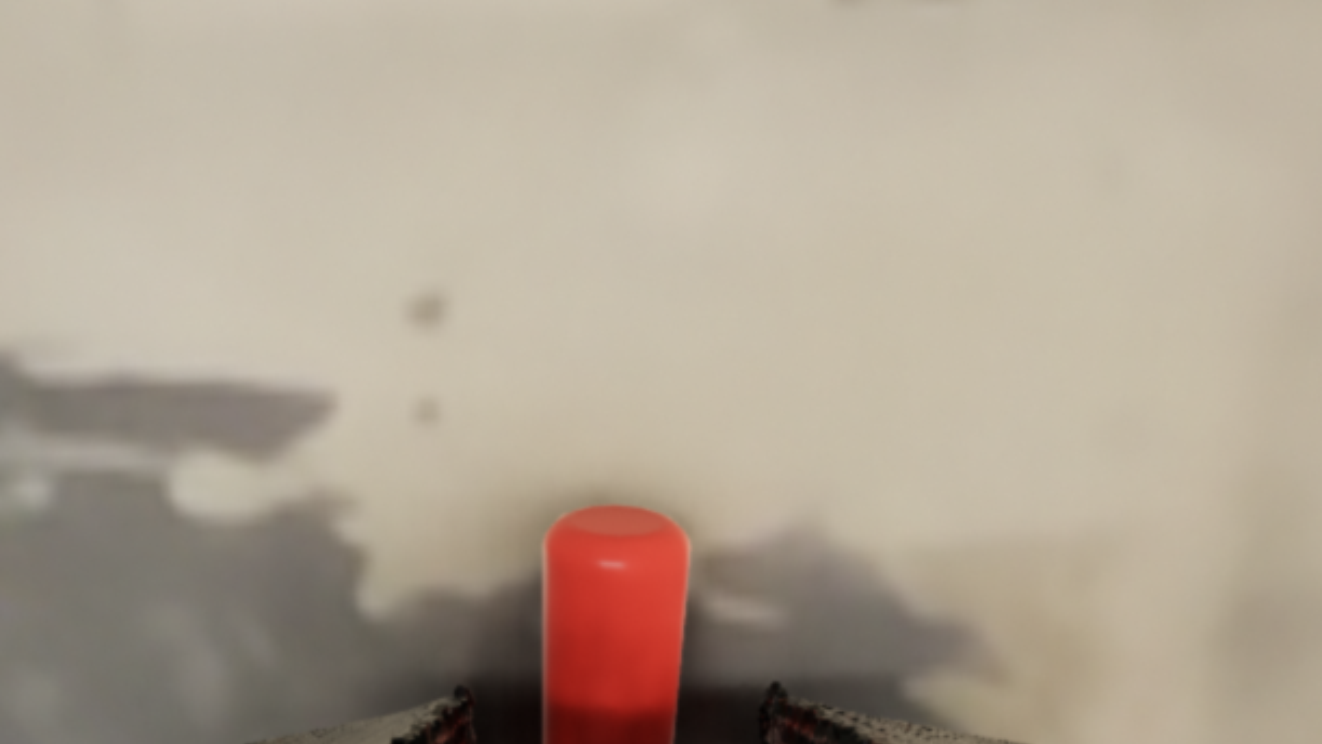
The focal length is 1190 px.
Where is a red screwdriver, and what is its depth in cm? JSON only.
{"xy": [619, 619], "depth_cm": 19.0}
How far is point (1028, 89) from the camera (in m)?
0.190
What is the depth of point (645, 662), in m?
0.194
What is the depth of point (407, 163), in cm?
19.2
